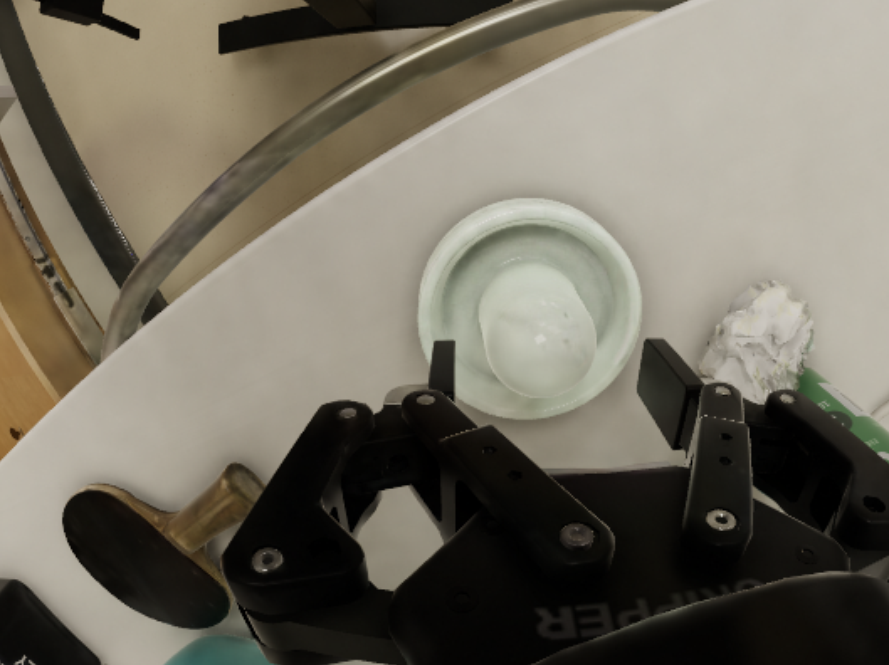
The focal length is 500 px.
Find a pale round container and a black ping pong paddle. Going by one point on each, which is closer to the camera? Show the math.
Pale round container: at (494, 291), depth ≈ 20.4 cm
Black ping pong paddle: at (177, 581), depth ≈ 29.1 cm
Compare the depths: 20.4 < 29.1
Closer to the camera: pale round container
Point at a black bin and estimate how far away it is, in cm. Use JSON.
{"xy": [17, 640], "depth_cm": 28.4}
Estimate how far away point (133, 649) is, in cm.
36.1
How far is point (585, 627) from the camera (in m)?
0.060
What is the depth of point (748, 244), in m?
0.222
